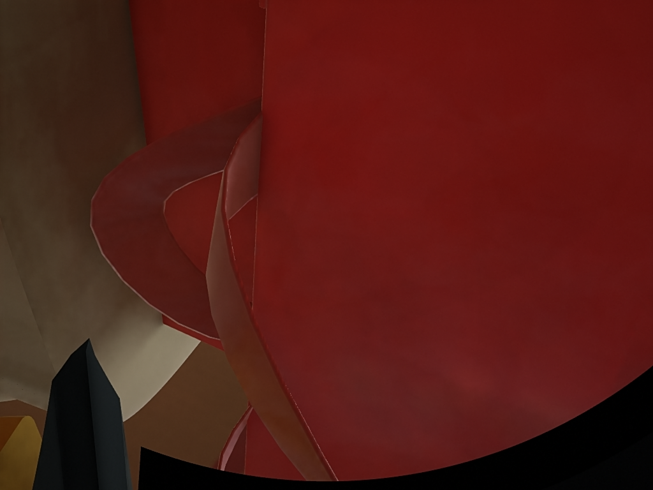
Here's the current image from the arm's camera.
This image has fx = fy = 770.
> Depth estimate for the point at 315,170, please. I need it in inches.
3.8
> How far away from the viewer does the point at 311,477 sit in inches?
3.2
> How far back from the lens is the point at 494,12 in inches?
2.9
